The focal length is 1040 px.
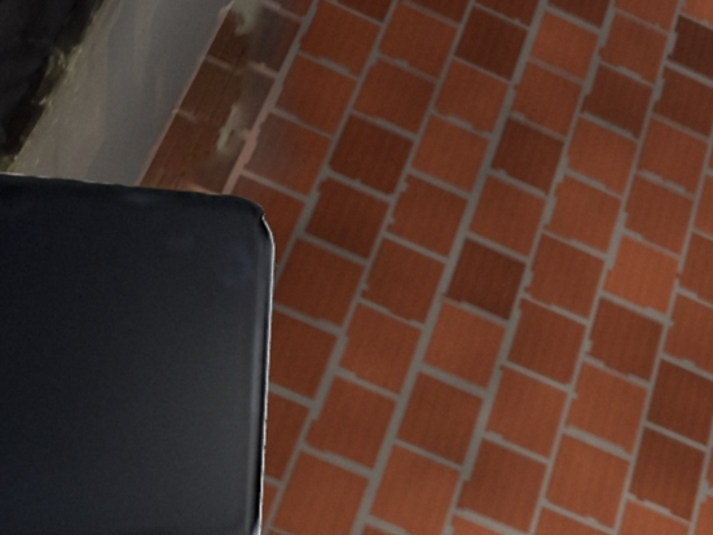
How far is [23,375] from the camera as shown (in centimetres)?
18.6

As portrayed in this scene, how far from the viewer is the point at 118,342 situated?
193mm

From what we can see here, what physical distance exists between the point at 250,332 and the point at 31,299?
0.041 meters

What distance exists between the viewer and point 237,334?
202mm

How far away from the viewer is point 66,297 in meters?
0.191

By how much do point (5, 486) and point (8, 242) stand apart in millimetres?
43

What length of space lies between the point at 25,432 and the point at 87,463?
1.2cm

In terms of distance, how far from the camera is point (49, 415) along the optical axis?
18.6 cm

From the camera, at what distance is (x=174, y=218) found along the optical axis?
0.201 meters

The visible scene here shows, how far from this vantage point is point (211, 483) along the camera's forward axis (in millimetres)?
195

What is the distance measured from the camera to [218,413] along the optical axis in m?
0.197

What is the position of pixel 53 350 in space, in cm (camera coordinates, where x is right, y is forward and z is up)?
(-5.5, 18.8, -1.5)

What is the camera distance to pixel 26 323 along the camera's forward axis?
0.188 meters

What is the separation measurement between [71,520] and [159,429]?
0.022 meters

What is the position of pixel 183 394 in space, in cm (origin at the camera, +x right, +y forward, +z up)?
(-3.3, 19.6, -2.4)

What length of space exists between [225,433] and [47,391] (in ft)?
0.111

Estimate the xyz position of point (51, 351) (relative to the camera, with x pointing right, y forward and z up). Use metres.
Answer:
(-0.055, 0.188, -0.015)
